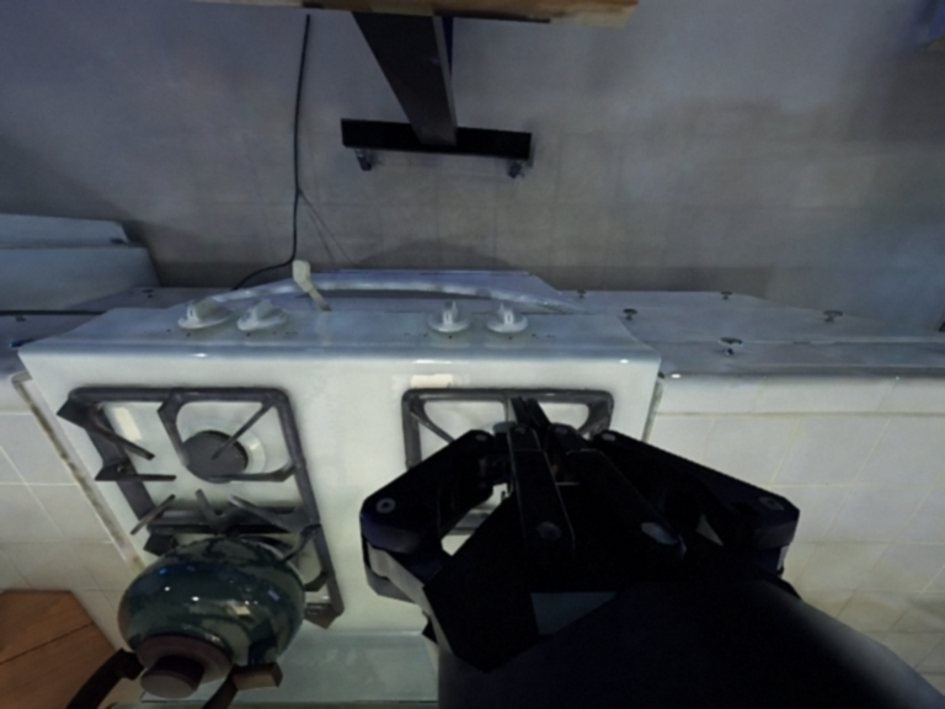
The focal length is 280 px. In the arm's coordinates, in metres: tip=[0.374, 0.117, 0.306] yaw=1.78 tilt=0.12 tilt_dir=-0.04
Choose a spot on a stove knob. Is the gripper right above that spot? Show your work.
Stove knob: at (512, 318)
Going straight down, the gripper lands at: (495, 325)
Error right in the image ≈ 0.021 m
Error up in the image ≈ 0.010 m
Image right, in the arm's axes = (cos(yaw), sin(yaw)) = (cos(1.78), sin(1.78)) = (-0.208, 0.978)
Image up, in the arm's axes = (-sin(yaw), cos(yaw)) = (-0.978, -0.208)
Move = error right × image right + error up × image up = 0.021 × (-0.208, 0.978) + 0.010 × (-0.978, -0.208) = (-0.014, 0.018) m
Goal = tip + move = (0.374, 0.117) + (-0.014, 0.018) = (0.360, 0.135) m
Length of the move = √((-0.014)² + 0.018²) = 0.023 m
Lined up (within 0.02 m)? 0.023 ≥ 0.02, so no
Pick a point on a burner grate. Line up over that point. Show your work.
Burner grate: at (416, 404)
Going straight down, the gripper lands at: (495, 325)
Error right in the image ≈ -0.097 m
Error up in the image ≈ -0.084 m
Image right, in the arm's axes = (cos(yaw), sin(yaw)) = (cos(1.78), sin(1.78)) = (-0.208, 0.978)
Image up, in the arm's axes = (-sin(yaw), cos(yaw)) = (-0.978, -0.208)
Move = error right × image right + error up × image up = -0.097 × (-0.208, 0.978) + (-0.084) × (-0.978, -0.208) = (0.102, -0.077) m
Goal = tip + move = (0.374, 0.117) + (0.102, -0.077) = (0.476, 0.040) m
Length of the move = √(0.102² + (-0.077)²) = 0.128 m
Lined up before moving (within 0.02 m)? 0.128 ≥ 0.02, so no
